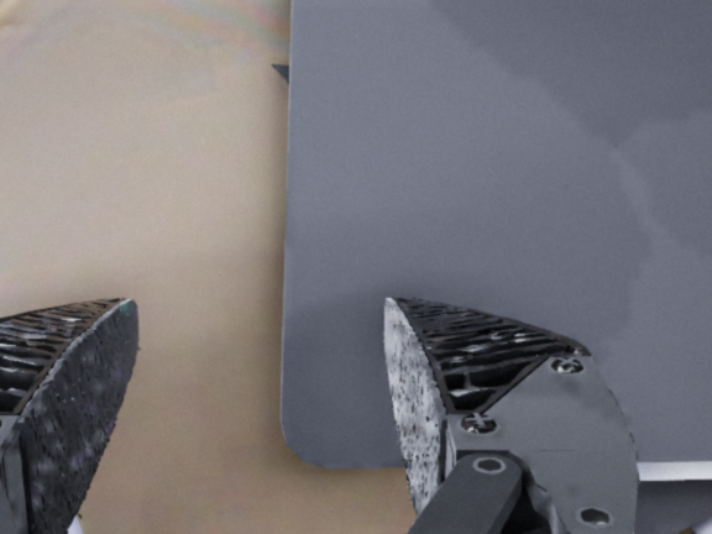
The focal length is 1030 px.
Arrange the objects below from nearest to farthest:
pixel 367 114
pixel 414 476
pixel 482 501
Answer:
1. pixel 482 501
2. pixel 414 476
3. pixel 367 114

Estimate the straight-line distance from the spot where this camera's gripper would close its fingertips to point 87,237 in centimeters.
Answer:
5.2

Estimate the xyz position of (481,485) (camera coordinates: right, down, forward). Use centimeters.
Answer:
(1.5, 2.6, 12.2)

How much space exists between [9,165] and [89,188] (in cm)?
1.8

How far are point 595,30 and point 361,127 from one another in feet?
0.191

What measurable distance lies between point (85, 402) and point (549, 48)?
131mm

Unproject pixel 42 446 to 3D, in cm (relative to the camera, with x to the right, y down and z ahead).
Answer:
(-4.4, 2.5, 14.4)

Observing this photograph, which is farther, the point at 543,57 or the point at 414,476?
the point at 543,57

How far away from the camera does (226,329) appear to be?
242 mm

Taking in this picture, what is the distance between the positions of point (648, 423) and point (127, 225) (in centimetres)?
13.1

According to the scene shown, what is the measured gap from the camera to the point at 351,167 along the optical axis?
22.6 centimetres

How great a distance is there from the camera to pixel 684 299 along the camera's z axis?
245 mm

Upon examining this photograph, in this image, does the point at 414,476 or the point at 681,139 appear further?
the point at 681,139

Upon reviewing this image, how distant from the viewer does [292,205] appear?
0.224m

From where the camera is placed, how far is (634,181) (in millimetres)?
240

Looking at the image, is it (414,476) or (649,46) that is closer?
(414,476)

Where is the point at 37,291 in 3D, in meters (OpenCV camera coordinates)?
(-0.073, 0.006, 0.233)

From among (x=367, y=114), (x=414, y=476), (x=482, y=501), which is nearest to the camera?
(x=482, y=501)

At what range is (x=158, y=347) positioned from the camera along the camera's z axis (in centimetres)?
24.0

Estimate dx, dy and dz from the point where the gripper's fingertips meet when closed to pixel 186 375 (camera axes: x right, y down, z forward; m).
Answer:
(-0.021, 0.016, 0.033)

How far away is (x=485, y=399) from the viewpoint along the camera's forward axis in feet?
0.481

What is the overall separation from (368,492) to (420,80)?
101mm

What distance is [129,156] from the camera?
0.233m

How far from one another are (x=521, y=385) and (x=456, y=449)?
0.022 meters

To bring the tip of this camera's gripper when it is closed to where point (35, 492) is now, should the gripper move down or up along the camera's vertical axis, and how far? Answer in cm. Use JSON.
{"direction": "down", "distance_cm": 2.1}

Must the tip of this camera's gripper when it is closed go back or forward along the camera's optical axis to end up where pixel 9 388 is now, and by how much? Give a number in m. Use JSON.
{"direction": "back", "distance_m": 0.058}

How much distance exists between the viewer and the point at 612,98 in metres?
0.237
